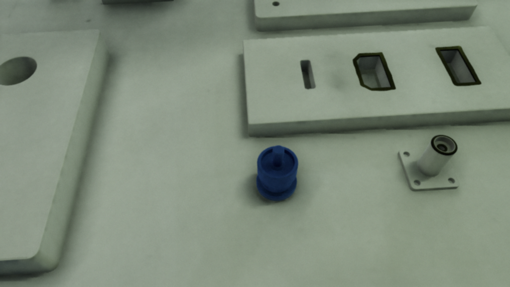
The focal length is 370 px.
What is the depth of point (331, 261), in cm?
11.9
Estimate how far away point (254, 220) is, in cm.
12.8
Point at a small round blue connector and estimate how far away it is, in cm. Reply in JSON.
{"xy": [274, 188], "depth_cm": 12.7}
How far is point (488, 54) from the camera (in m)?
0.161
